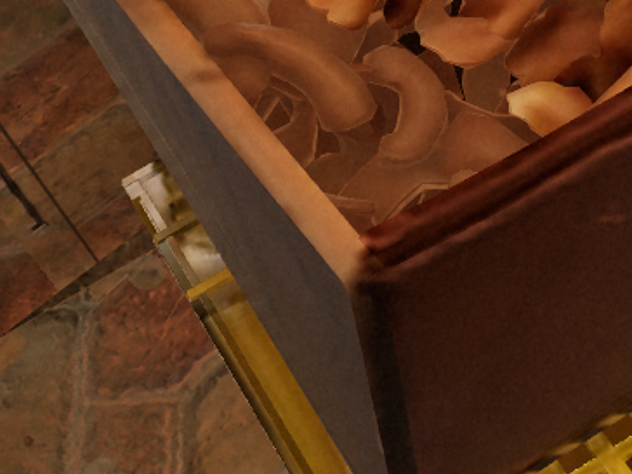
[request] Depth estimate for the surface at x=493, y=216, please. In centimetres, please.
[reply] 29 cm
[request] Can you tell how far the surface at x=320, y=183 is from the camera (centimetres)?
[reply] 43 cm
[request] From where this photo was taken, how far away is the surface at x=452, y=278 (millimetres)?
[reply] 305 mm
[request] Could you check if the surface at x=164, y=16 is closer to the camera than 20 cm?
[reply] No
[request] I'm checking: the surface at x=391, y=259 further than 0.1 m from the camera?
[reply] Yes
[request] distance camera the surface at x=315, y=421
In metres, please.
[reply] 0.47 m
